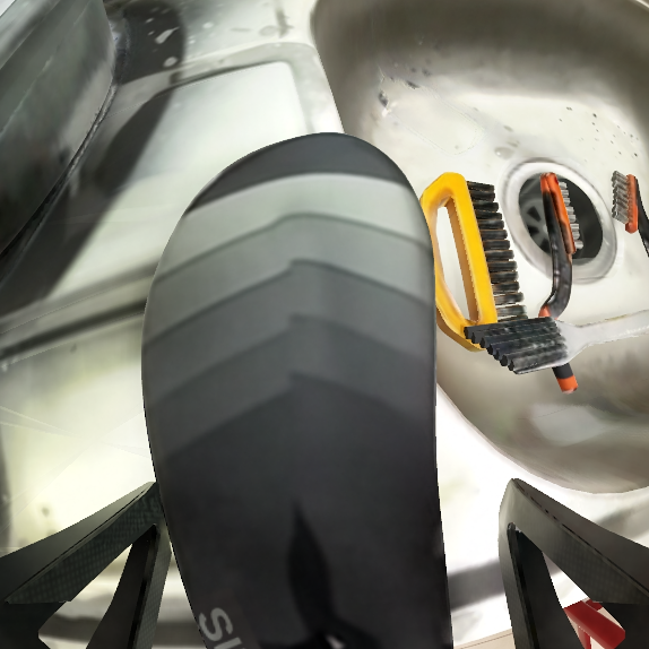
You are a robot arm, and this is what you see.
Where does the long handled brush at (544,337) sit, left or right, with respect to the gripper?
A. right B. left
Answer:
A.
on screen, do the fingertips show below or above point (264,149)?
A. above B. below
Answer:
B.
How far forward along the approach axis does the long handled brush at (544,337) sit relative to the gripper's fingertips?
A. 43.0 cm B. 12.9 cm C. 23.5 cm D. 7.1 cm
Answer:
B.
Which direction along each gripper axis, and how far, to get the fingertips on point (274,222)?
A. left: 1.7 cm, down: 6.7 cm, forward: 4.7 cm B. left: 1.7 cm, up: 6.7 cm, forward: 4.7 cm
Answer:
B.
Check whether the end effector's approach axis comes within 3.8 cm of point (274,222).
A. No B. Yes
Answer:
A.
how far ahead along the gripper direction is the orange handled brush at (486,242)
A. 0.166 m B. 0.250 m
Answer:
A.
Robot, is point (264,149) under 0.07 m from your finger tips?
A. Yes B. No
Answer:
B.
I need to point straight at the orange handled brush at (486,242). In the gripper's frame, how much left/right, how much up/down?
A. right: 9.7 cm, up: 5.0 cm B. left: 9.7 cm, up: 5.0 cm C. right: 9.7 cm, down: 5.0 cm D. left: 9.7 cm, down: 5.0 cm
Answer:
A.
